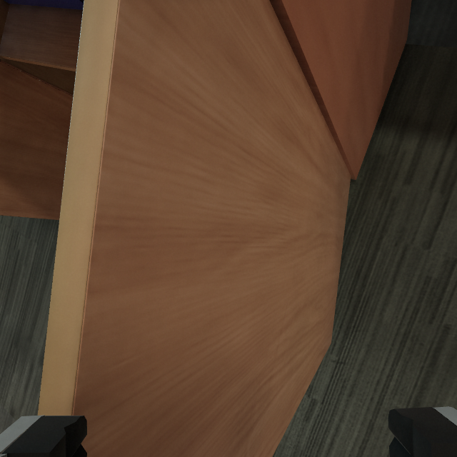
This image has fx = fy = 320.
<question>aligned with the point at (230, 382) within 30 mm? (yes/no)</question>
<answer>no</answer>
<question>You're looking through the wrist camera. How would you move to aim straight at the point at (300, 253)?</question>
<answer>95 mm to the right; 38 mm up</answer>
<question>so is the point at (156, 48) left of the tool tip or what
(yes/no)</question>
<answer>yes</answer>
